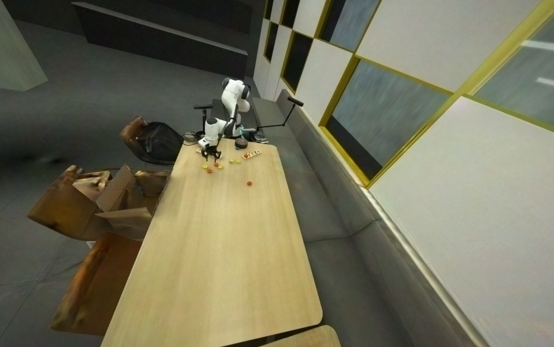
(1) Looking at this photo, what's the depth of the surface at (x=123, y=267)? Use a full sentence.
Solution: The estimated depth of the surface at (x=123, y=267) from the camera is 89.2 centimeters.
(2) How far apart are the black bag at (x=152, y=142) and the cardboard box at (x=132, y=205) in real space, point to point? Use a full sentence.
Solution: A straight line from the black bag at (x=152, y=142) to the cardboard box at (x=132, y=205) would be 62.6 centimeters long.
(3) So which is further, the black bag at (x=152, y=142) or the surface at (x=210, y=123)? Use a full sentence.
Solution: Between the black bag at (x=152, y=142) and the surface at (x=210, y=123), the object deeper in the scene is the black bag at (x=152, y=142).
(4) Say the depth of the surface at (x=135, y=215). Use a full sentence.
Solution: Seen from the camera, the surface at (x=135, y=215) lies at a depth of 88.6 centimeters.
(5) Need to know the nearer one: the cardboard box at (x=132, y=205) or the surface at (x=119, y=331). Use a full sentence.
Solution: Of the cardboard box at (x=132, y=205) and the surface at (x=119, y=331), the lower depth value goes to the surface at (x=119, y=331).
